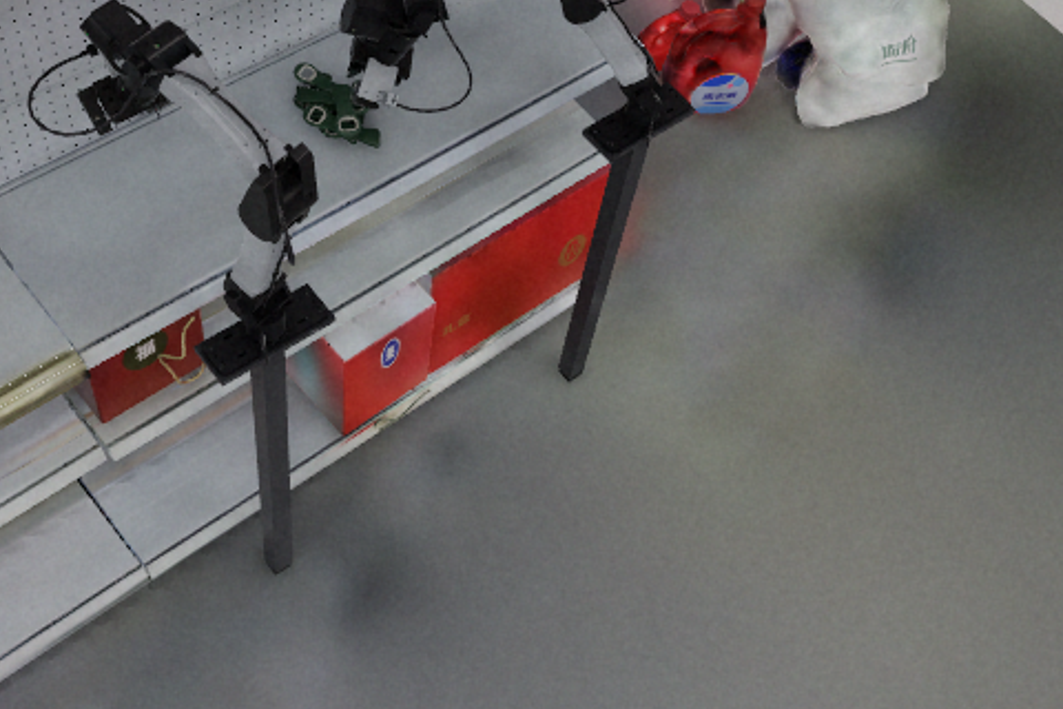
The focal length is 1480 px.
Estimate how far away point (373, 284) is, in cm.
278.5
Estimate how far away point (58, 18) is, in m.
2.253
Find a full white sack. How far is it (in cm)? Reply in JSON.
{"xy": [880, 47], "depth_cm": 386.5}
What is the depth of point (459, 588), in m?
3.106
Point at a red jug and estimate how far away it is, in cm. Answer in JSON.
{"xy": [736, 49], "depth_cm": 375.6}
